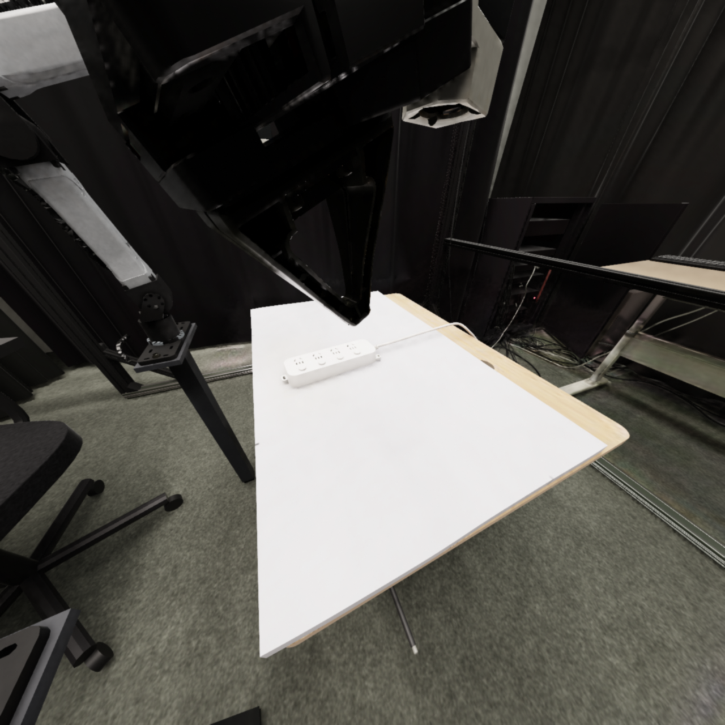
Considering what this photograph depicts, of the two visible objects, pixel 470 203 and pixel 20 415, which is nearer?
pixel 20 415

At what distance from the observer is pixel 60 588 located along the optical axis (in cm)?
69.0

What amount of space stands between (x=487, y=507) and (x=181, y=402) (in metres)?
1.64

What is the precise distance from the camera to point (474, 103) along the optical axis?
9.1 centimetres

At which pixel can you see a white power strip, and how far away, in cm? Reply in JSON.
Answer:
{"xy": [314, 365], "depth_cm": 46.1}

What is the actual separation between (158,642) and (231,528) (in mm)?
272

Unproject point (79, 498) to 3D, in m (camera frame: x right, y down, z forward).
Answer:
(-1.042, 0.501, 0.812)

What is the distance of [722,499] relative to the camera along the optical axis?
880mm

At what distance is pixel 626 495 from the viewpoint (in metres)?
0.90

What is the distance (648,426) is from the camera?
3.830ft

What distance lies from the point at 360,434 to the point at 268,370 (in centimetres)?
26.9

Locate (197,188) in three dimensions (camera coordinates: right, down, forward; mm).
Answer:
(-37, -39, 50)

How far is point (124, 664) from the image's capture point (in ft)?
1.88

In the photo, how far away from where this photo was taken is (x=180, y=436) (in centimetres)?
113.9

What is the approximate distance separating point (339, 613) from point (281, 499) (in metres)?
0.12

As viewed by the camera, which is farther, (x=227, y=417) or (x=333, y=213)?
(x=227, y=417)

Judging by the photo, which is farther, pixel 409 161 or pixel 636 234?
pixel 409 161

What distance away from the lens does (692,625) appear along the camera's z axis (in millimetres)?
621
